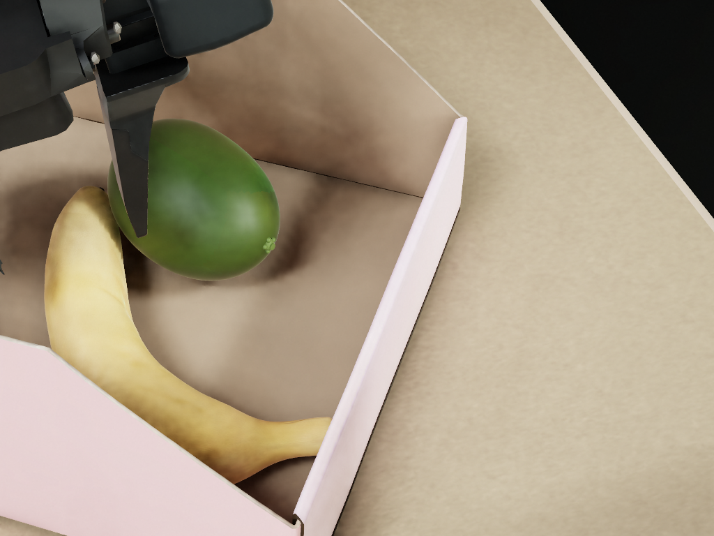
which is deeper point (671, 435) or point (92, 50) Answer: point (671, 435)
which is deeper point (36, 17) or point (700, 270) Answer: point (700, 270)
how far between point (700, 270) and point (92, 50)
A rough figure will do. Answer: 0.30 m
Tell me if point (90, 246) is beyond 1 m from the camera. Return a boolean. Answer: false
